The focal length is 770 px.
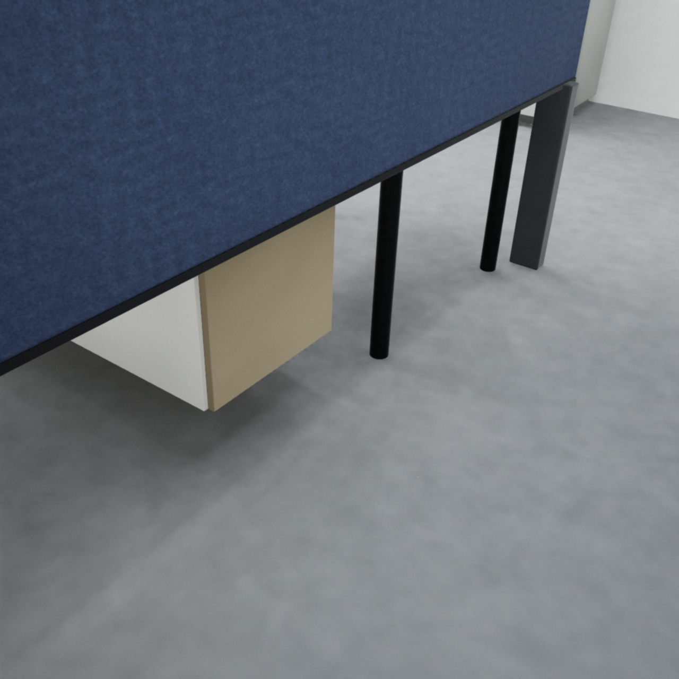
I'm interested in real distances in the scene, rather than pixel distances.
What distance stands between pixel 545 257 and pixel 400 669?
1163mm

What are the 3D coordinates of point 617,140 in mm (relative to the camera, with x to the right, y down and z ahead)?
(929, -663, 2573)

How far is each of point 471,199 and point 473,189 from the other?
7.6cm

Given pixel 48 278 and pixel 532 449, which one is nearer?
pixel 48 278

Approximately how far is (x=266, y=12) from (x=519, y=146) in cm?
185.3

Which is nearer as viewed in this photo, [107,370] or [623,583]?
[623,583]

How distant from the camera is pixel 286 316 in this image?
1.16 meters

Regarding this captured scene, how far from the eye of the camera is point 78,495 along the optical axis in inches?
43.80

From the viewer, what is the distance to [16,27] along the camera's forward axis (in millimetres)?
575

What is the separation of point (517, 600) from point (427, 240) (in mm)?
1059

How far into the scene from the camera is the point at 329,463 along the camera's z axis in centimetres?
118.7

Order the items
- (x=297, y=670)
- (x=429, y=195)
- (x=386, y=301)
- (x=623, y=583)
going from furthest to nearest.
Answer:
(x=429, y=195) > (x=386, y=301) > (x=623, y=583) > (x=297, y=670)

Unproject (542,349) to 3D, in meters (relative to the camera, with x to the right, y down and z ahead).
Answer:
(0.391, 0.019, 1.480)

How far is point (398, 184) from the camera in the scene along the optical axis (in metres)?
1.25

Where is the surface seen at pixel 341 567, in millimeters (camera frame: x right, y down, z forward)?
(2, 301, 1017)

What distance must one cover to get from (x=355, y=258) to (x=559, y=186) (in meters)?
0.77

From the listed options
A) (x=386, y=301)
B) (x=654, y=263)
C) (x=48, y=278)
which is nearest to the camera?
(x=48, y=278)

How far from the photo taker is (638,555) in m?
1.05

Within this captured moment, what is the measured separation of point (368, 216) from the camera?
1.98m

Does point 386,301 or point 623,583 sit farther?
point 386,301

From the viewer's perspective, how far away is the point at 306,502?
3.658ft

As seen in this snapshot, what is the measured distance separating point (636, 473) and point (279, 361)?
1.896 feet

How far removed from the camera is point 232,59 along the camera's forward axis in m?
0.77
